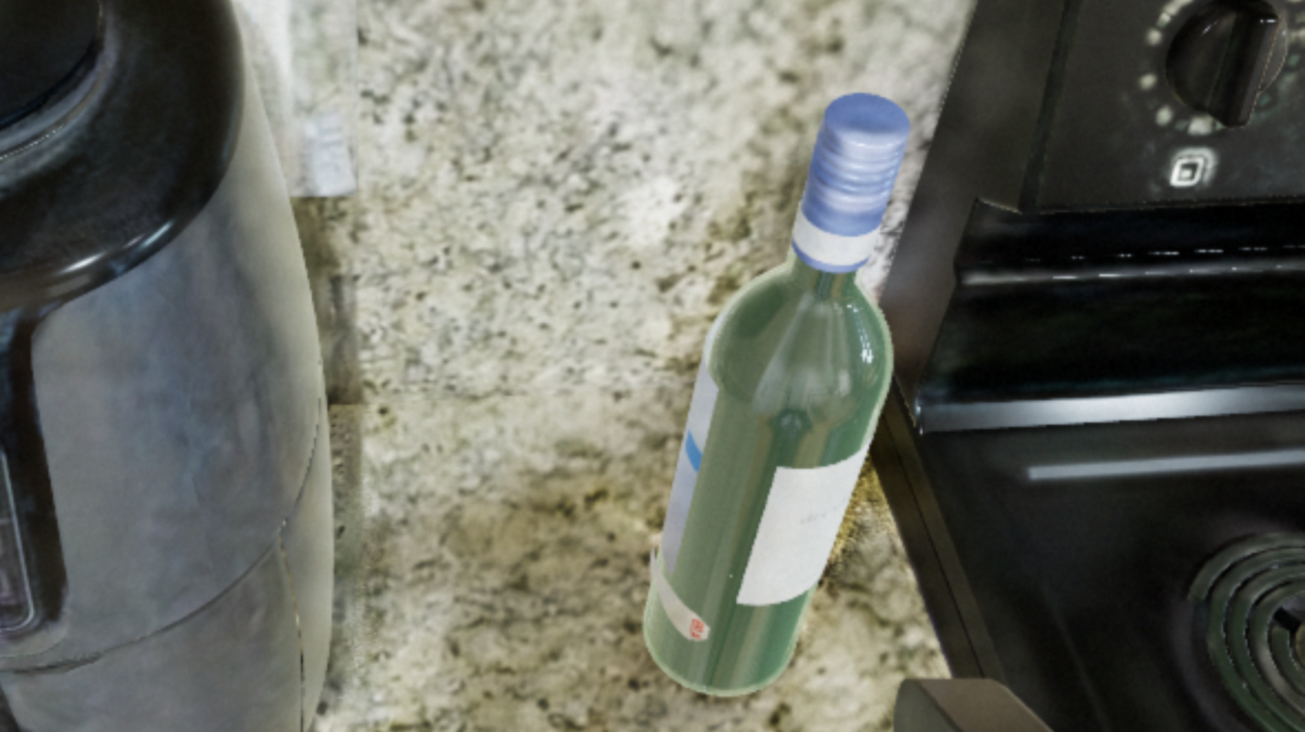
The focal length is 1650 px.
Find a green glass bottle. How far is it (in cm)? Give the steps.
Pixel: (812, 403)
Opposite edges: (699, 370), (877, 416)
Span in the image = sqrt((877 - 699)^2 + (416 - 370)^2) = 184 px
Actual span: about 7.1 cm
Distance = focal length * actual span / span in the image = 1650 * 7.1 / 184 = 63.7 cm
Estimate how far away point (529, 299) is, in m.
0.844
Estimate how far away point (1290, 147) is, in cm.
69.0
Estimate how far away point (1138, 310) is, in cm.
78.5
